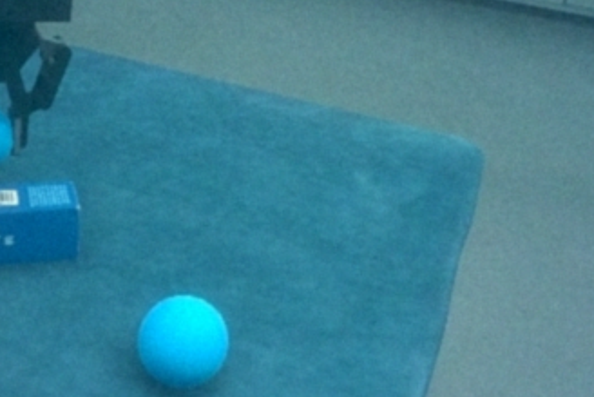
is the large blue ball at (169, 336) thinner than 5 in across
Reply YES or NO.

YES

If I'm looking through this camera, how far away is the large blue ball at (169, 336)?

19 in

